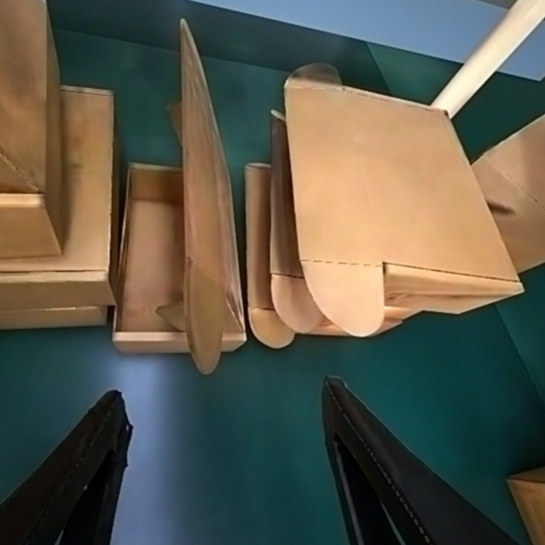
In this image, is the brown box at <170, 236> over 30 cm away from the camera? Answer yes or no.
Yes
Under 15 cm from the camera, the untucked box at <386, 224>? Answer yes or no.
No
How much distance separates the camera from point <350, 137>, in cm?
Around 25.9 cm
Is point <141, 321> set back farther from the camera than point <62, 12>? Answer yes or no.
No
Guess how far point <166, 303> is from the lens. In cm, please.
Around 32.5 cm
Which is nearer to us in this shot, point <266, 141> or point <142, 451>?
Point <142, 451>
